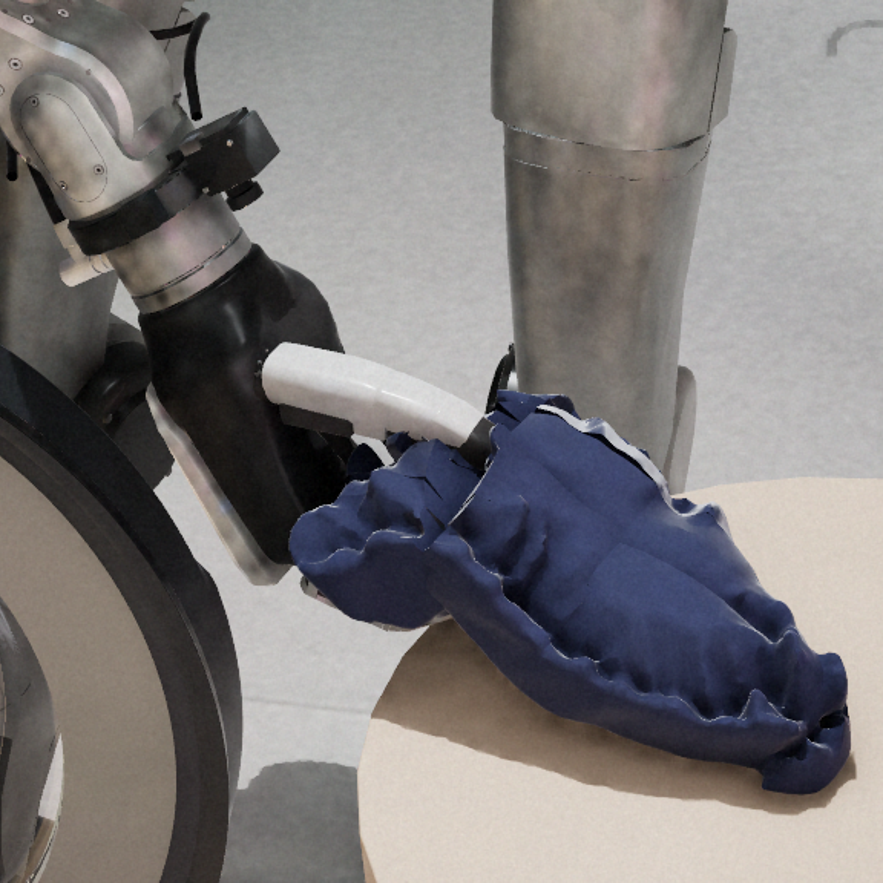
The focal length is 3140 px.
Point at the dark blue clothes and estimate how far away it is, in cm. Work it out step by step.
Position in the image: (564, 574)
Edge pixels: (349, 455), (847, 690)
Size in pixels = sqrt((847 - 349)**2 + (690 - 455)**2) = 551 px
Physical size ~ 21.2 cm
Depth = focal length * physical size / size in pixels = 3140 * 21.2 / 551 = 120.8 cm
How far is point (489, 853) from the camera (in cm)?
110.4
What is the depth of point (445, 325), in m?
2.208
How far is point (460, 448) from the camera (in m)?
1.147
